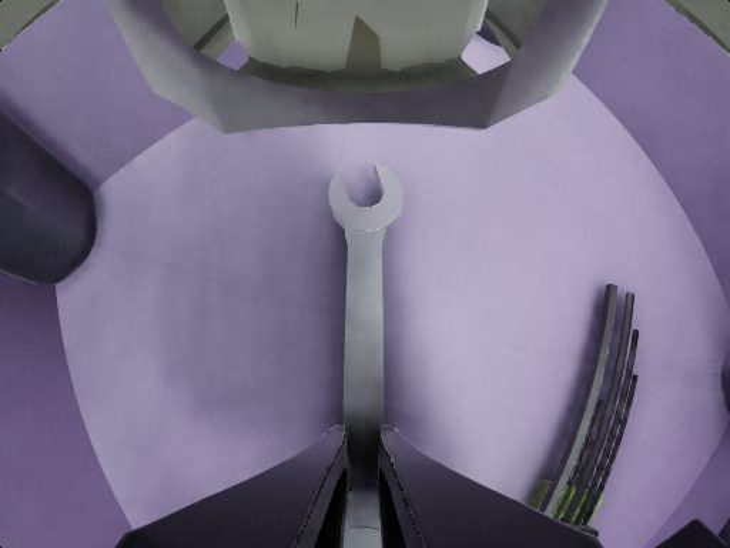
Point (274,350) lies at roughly 11.5cm from the camera.
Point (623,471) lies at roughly 9.2cm from the camera.
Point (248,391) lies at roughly 11.0cm from the camera.
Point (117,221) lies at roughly 13.4cm from the camera.
